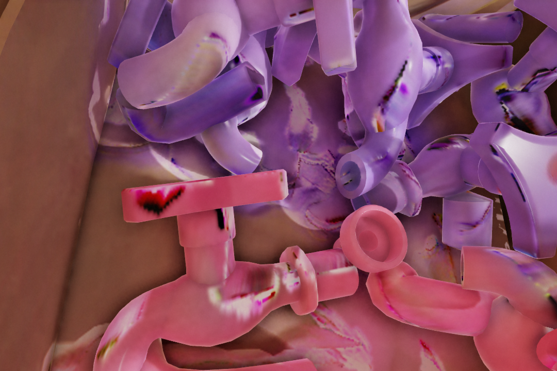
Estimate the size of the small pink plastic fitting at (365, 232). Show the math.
Physical size ≈ 2.5 cm
Edge pixels: (346, 217), (401, 261)
Size in the image = √((401 − 346)² + (261 − 217)²) = 70 px
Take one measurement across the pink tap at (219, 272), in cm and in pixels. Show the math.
Physical size ≈ 5.3 cm
Edge pixels: (207, 178), (228, 342)
Size in the image = √((228 − 207)² + (342 − 178)²) = 165 px
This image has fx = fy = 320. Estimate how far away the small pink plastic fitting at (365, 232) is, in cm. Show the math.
Depth = focal length × physical size ÷ size in the image = 320 × 2.5 ÷ 70 = 11.4 cm
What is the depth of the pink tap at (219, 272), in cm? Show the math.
Depth = focal length × physical size ÷ size in the image = 320 × 5.3 ÷ 165 = 10.3 cm
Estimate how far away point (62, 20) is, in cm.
8.5
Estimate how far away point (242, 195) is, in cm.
9.9
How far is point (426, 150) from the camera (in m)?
0.149
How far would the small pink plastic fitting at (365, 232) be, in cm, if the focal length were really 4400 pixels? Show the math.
Depth = focal length × physical size ÷ size in the image = 4400 × 2.5 ÷ 70 = 157.1 cm
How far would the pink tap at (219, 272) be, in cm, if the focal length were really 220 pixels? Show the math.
Depth = focal length × physical size ÷ size in the image = 220 × 5.3 ÷ 165 = 7.1 cm
